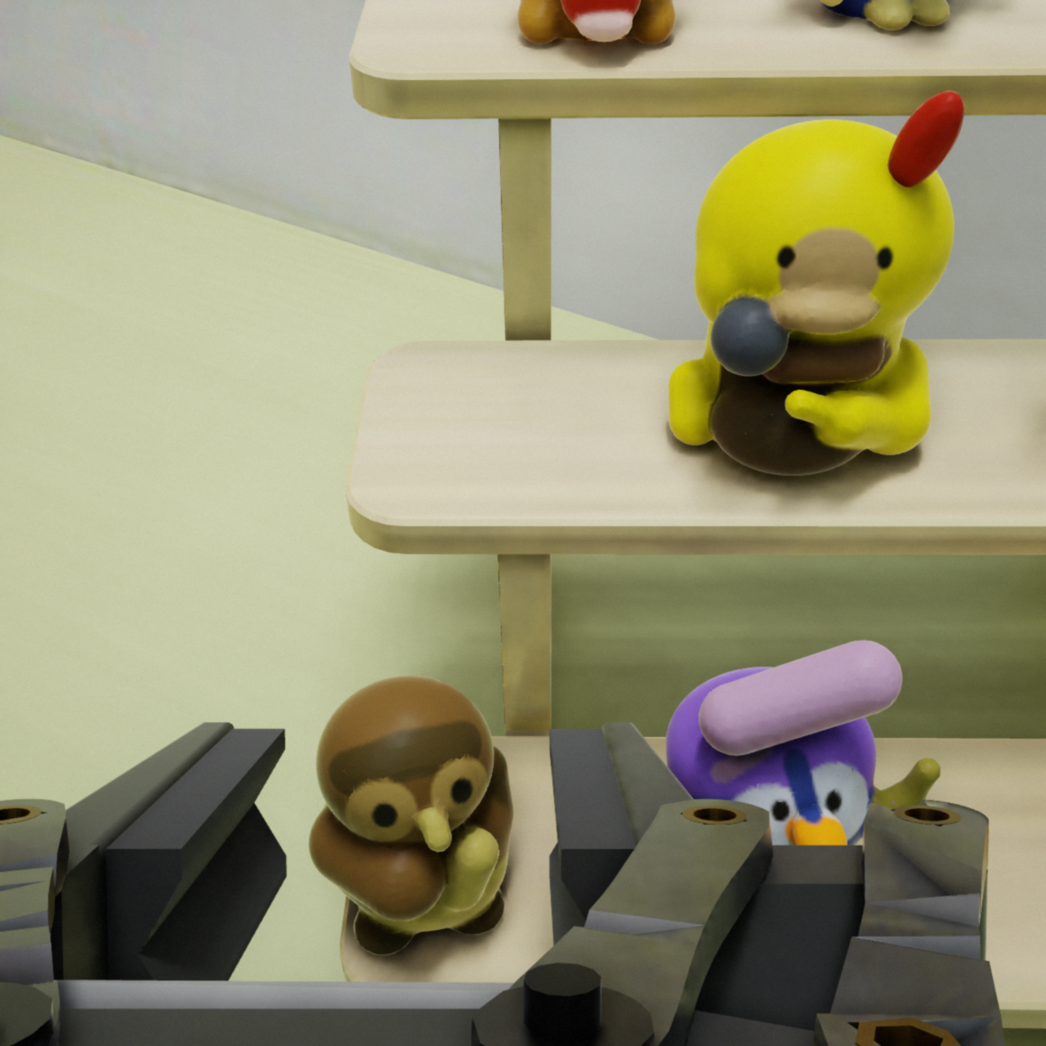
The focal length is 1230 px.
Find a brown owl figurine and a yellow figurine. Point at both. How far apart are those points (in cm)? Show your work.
Brown owl figurine: pixel (417, 764), depth ≈ 17.4 cm
Yellow figurine: pixel (854, 198), depth ≈ 17.4 cm
Difference in the image plane ≈ 10.1 cm
Depth difference = 17.4 - 17.4 = 0.0 cm
Straight-line distance = √(difference in the image plane² + depth difference²) = √(10.1² + 0.0²) = 10.1 cm
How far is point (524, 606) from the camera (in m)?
0.215
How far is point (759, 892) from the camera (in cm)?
10.9
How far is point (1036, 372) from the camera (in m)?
0.223
